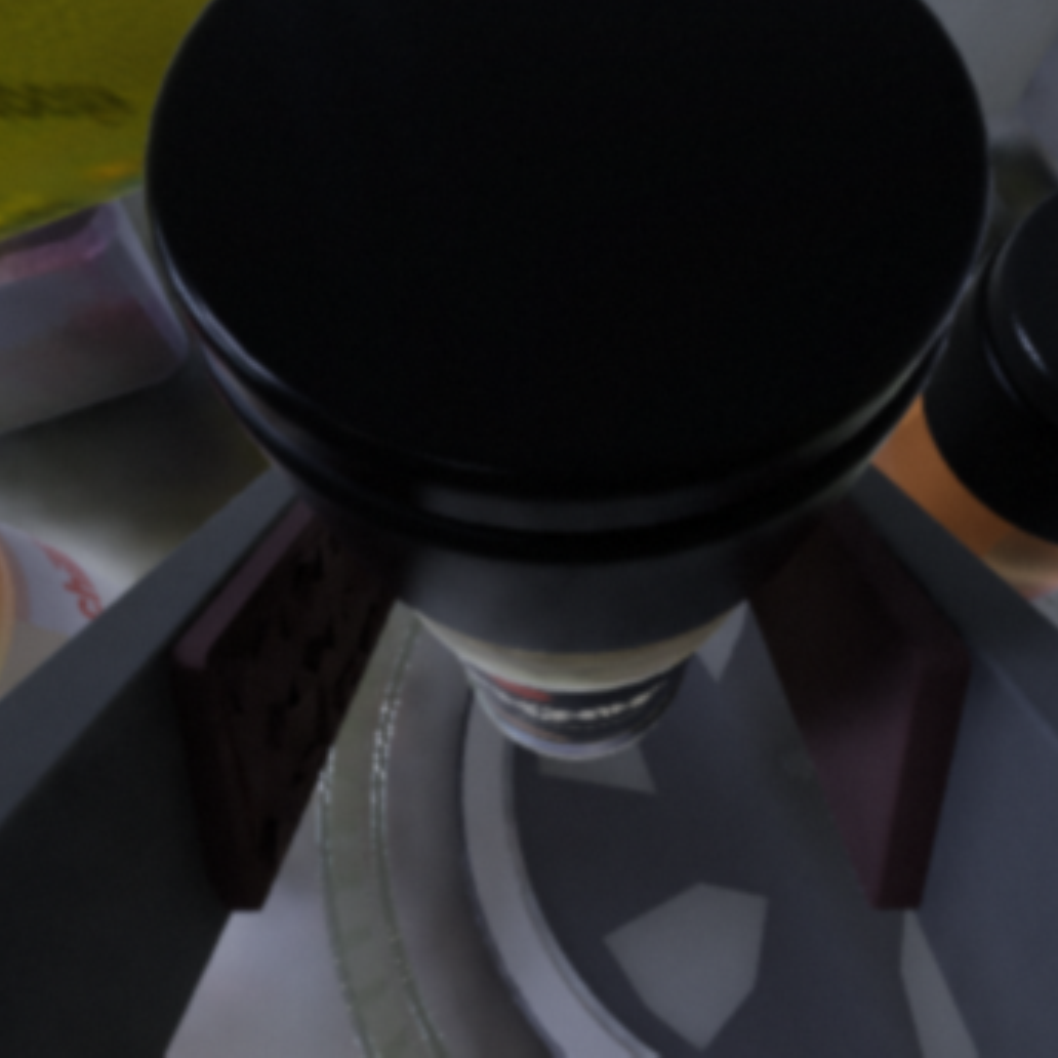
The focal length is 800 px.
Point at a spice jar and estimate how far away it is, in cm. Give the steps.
Position in the image: (472, 250)
Edge pixels: (150, 241), (984, 241)
Size in the image = 984 - 150 = 834 px
Actual size: about 3.5 cm
Depth = focal length * actual size / size in the image = 800 * 3.5 / 834 = 3.4 cm
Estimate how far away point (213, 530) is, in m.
0.057
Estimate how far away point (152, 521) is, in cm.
21.3
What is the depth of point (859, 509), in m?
0.061
